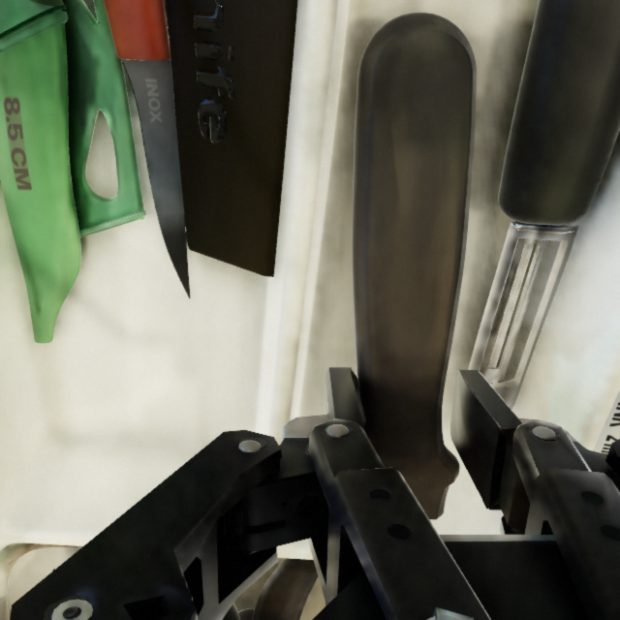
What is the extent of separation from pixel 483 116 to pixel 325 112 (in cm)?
6.5

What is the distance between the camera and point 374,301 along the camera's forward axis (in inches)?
5.92

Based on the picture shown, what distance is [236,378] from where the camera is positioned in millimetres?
213

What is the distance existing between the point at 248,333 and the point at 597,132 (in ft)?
0.400

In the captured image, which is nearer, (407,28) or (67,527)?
(407,28)

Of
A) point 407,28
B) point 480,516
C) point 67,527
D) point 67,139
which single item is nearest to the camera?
point 407,28

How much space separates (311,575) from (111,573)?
6.94 inches

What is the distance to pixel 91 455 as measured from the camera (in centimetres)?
21.7

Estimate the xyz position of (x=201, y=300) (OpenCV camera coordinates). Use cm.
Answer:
(-3.7, -0.3, 19.7)

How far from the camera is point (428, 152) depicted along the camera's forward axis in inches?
5.54

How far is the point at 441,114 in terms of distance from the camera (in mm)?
138

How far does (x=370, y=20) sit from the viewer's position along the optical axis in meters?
0.156

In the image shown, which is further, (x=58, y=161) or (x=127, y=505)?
(x=127, y=505)

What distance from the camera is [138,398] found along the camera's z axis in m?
0.216

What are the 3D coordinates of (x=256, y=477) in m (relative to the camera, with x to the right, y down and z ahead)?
(-0.010, 0.032, 0.111)

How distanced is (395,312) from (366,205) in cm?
2.8

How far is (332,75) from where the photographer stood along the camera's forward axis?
13.0 centimetres
